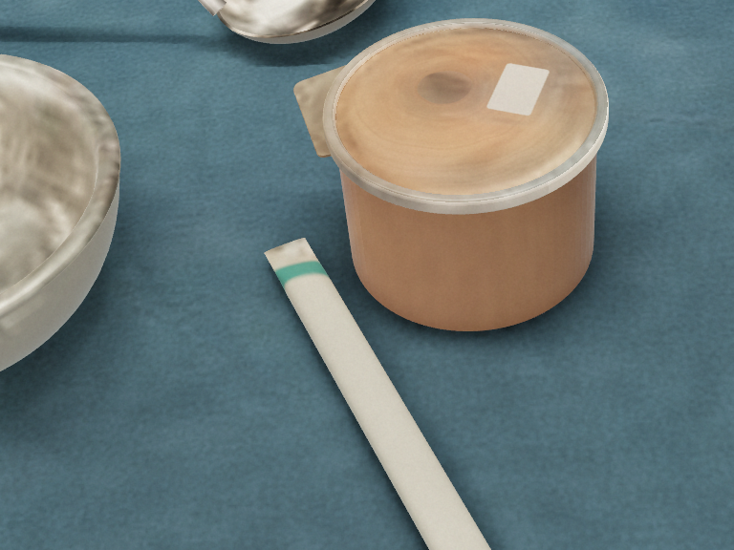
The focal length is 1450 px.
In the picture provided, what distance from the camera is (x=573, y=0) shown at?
0.56m

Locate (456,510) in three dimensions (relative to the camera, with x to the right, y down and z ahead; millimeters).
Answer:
(24, 64, 393)

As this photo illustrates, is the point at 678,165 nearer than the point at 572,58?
No

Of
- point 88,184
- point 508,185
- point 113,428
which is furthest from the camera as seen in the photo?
point 88,184

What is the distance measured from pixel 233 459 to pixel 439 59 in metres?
0.14

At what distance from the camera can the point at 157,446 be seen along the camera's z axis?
42.9 centimetres

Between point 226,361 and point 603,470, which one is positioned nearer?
point 603,470

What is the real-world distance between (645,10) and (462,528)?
0.813ft

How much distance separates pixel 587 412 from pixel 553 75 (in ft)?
0.34

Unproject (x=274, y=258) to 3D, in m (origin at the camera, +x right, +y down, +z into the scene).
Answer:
(-0.030, -0.005, 0.470)

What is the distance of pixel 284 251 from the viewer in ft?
1.55

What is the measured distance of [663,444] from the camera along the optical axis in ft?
1.36

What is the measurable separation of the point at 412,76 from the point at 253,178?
8.5 centimetres

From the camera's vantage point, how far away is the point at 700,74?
20.59 inches

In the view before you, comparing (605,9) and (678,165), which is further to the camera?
(605,9)

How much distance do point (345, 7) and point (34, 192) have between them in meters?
0.15

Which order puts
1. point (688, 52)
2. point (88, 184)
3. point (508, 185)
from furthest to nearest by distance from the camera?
point (688, 52) > point (88, 184) > point (508, 185)

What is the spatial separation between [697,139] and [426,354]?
0.430 feet

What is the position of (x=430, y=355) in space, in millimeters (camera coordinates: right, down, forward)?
(19, 25, 444)

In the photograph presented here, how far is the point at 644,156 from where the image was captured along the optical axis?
1.628ft

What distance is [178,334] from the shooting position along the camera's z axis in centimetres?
45.9

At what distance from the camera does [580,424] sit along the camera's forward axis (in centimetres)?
42.1

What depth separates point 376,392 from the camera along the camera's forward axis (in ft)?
1.39
